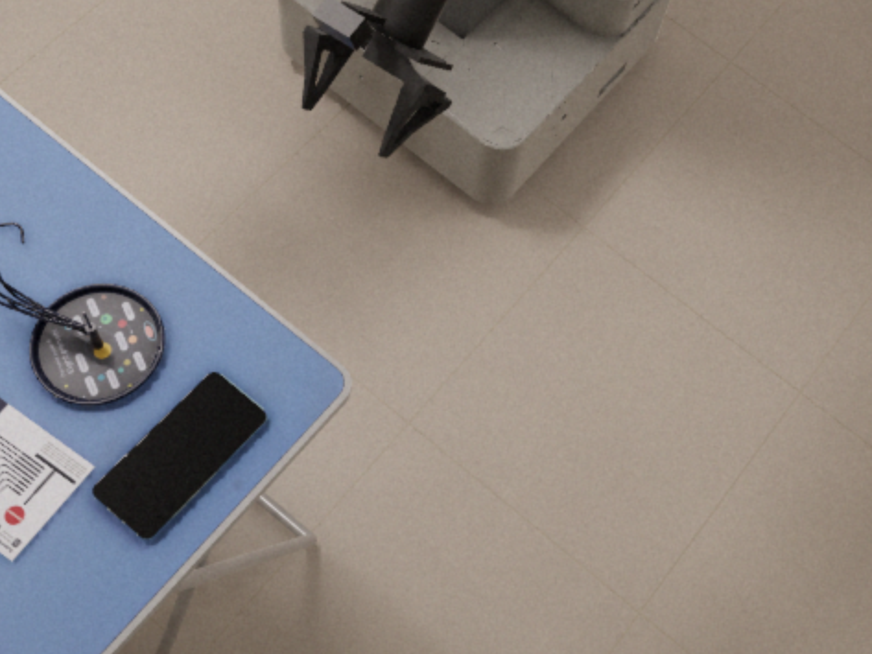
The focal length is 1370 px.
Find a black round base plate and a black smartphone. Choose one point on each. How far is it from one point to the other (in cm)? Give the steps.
Black round base plate: pixel (137, 341), depth ≈ 134.0 cm
Black smartphone: pixel (198, 424), depth ≈ 130.5 cm
Gap in the image plane ≈ 10.2 cm
Depth gap = 134.0 - 130.5 = 3.5 cm
Straight-line distance = sqrt(gap in the image plane^2 + depth gap^2) = sqrt(10.2^2 + 3.5^2) = 10.8 cm
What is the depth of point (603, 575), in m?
2.055
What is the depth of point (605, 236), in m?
2.318
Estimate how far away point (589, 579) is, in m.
2.049
